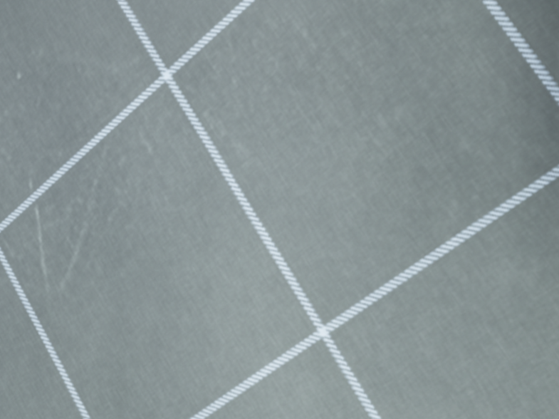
depth reading for the spot at pixel x=433, y=402: 27.5 cm
camera range to the spot at pixel x=177, y=255: 31.7 cm
distance camera to the spot at pixel x=247, y=219: 30.4 cm
the spot at pixel x=60, y=65 z-depth: 33.9 cm
the spot at pixel x=253, y=139 distance from viewpoint: 30.2 cm
range to the spot at pixel x=45, y=234: 34.4 cm
